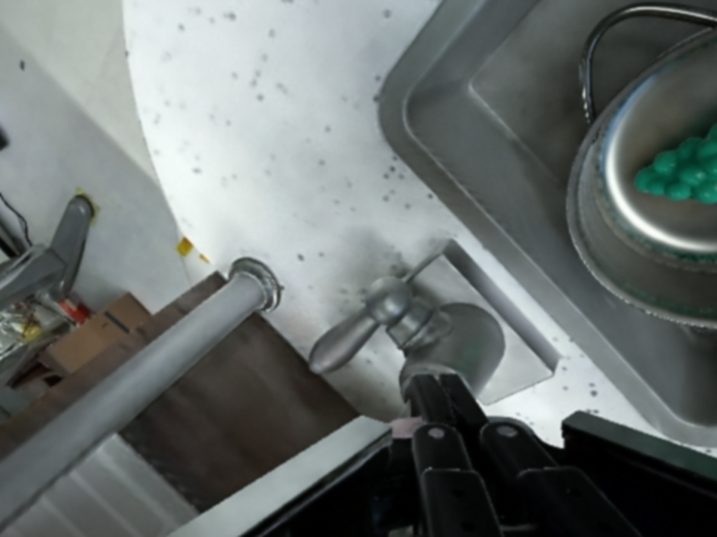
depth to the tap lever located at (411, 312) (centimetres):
24.8
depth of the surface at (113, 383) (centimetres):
25.1
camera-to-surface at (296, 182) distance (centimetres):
30.4
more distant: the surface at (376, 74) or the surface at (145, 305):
surface at (145, 305)
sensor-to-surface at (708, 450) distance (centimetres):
26.5
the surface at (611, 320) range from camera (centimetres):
26.9
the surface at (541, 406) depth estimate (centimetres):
29.9
